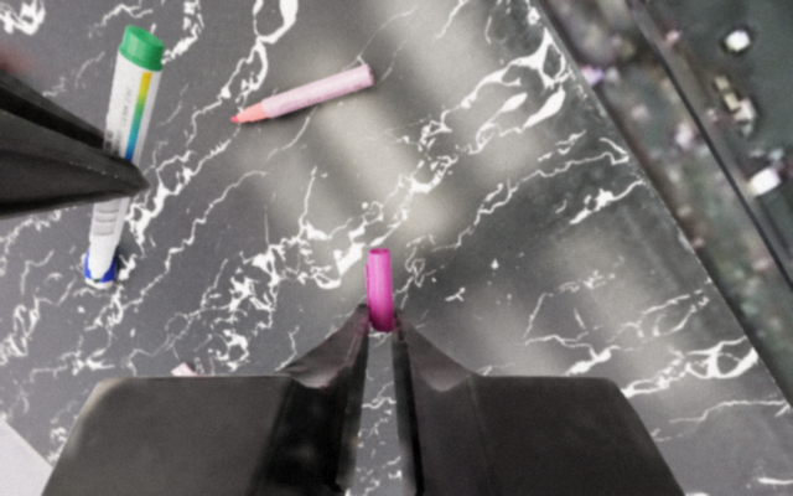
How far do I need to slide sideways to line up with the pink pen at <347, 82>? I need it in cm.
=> Approximately 1.9 centimetres to the left.
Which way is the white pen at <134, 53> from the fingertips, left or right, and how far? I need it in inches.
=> Approximately 2.9 inches to the left.
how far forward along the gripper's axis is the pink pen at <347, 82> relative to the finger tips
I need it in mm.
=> Around 109 millimetres forward.
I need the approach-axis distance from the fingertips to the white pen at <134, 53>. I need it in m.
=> About 0.027 metres.
